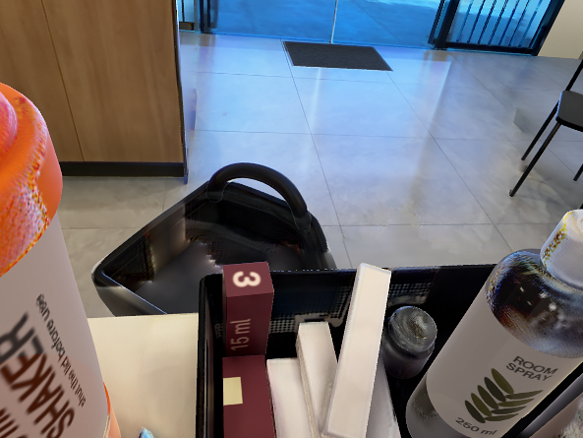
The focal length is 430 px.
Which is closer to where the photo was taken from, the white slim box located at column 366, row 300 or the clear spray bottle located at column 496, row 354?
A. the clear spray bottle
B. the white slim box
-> A. the clear spray bottle
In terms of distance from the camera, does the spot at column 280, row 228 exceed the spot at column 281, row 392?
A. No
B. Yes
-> B. Yes
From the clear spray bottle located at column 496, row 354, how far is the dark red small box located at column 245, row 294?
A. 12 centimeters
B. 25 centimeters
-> A. 12 centimeters
